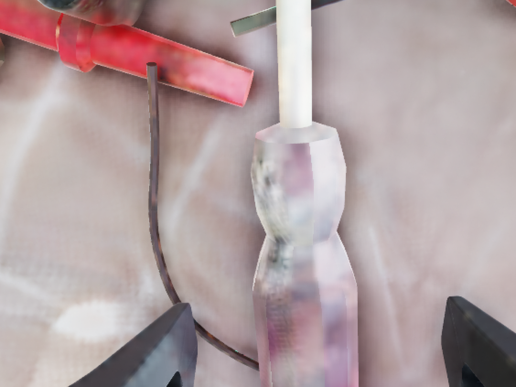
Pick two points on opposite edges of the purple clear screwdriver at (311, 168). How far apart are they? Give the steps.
Real size ≈ 1.8 cm
Edge pixels: (250, 169), (345, 168)
Apparent size = √((345 - 250)² + (169 - 168)²) = 95 px
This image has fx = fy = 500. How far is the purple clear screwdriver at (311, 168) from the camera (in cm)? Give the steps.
Depth = focal length × real size / apparent size = 500 × 1.8 / 95 = 9.5 cm
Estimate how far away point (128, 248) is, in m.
0.122
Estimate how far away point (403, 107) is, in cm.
11.5
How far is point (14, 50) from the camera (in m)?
0.110
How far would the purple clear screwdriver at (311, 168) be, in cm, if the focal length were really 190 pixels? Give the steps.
Depth = focal length × real size / apparent size = 190 × 1.8 / 95 = 3.6 cm
